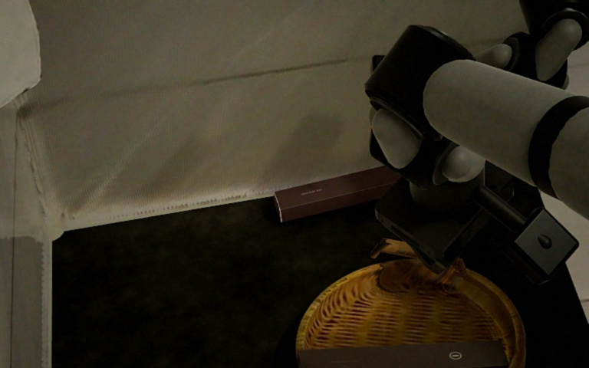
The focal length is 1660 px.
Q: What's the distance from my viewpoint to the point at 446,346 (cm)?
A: 154 centimeters.
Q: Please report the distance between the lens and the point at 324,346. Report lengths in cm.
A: 159 centimeters.
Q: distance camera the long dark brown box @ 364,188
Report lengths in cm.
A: 173 centimeters.
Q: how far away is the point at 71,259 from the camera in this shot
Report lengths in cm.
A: 172 centimeters.
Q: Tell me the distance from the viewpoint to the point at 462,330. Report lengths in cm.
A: 159 centimeters.
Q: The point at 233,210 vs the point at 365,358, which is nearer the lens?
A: The point at 365,358.
